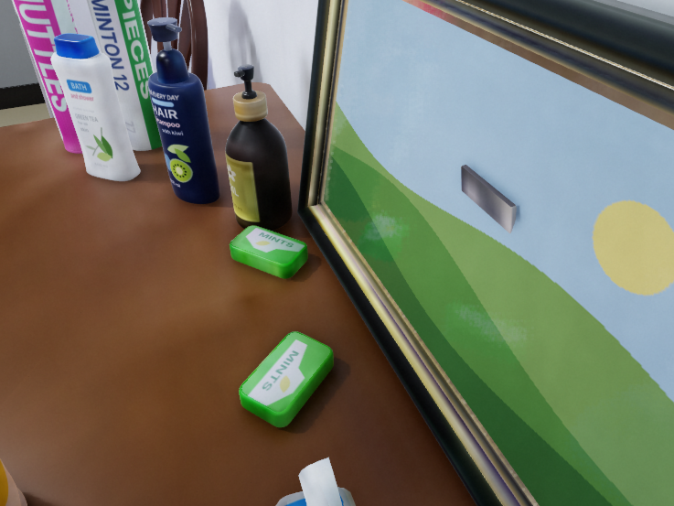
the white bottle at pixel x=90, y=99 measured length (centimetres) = 21.1
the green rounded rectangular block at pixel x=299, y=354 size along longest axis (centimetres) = 8.6
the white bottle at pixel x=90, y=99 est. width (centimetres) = 7.3
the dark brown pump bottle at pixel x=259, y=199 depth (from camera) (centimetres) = 65.4
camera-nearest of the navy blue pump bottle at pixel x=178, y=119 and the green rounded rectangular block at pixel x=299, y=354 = green rounded rectangular block
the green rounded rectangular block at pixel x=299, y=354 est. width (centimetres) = 5.4
